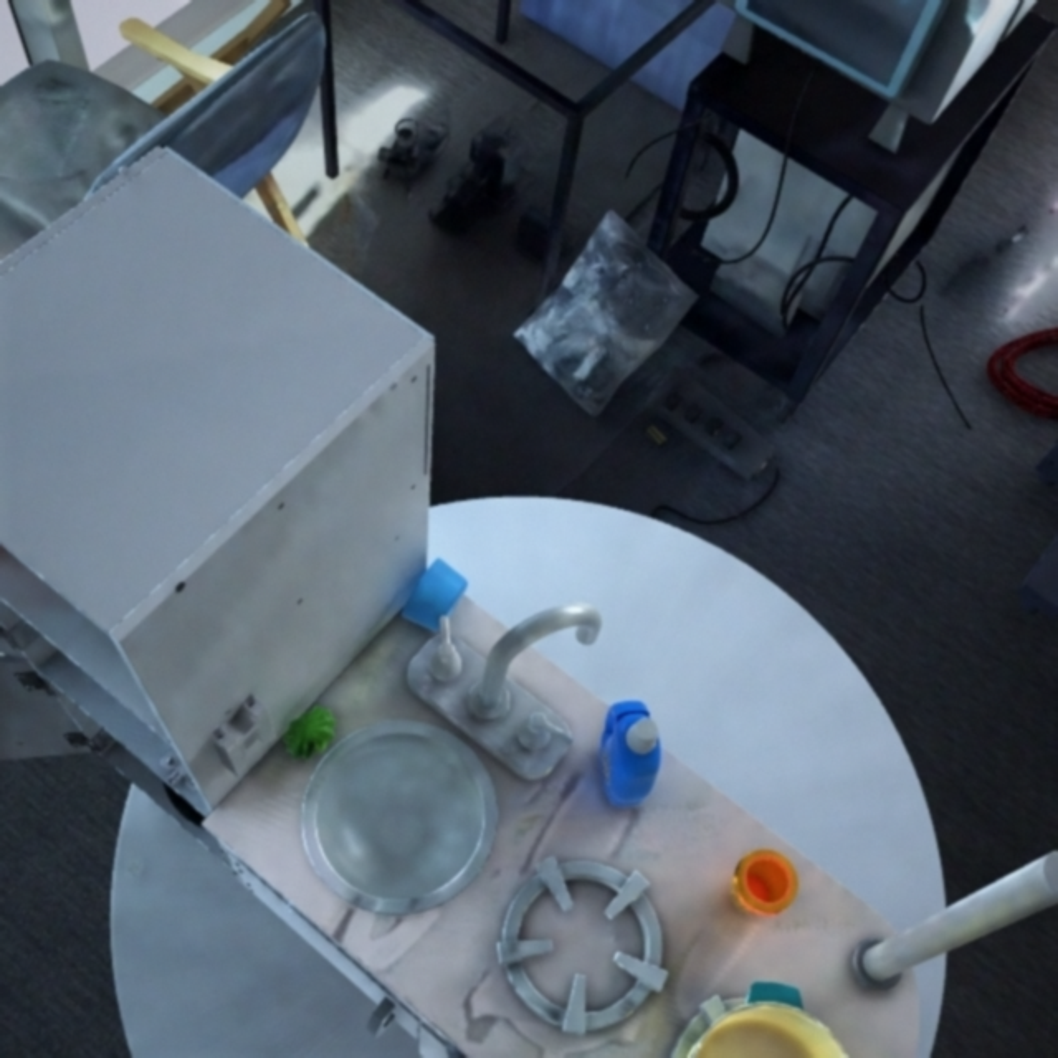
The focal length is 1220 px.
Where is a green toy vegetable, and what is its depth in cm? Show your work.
Pixel: (314, 738)
Edges: (287, 750), (333, 717)
Size in the image = √((333 - 287)² + (750 - 717)²) = 57 px
Real size ≈ 4.7 cm
Distance from the camera = focal length × real size / size in the image = 1220 × 4.7 / 57 = 100.6 cm
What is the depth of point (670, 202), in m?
2.384
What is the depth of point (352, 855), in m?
1.066
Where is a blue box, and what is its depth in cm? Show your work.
Pixel: (437, 600)
Edges: (418, 622), (454, 568)
Size in the image = √((454 - 418)² + (622 - 568)²) = 65 px
Real size ≈ 5.8 cm
Distance from the camera = focal length × real size / size in the image = 1220 × 5.8 / 65 = 108.9 cm
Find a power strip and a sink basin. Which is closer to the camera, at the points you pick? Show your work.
Power strip: at (743, 442), depth ≈ 261.4 cm
Sink basin: at (428, 794), depth ≈ 110.1 cm
Comparison: 110.1 < 261.4
Closer: sink basin
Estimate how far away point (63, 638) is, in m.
0.921
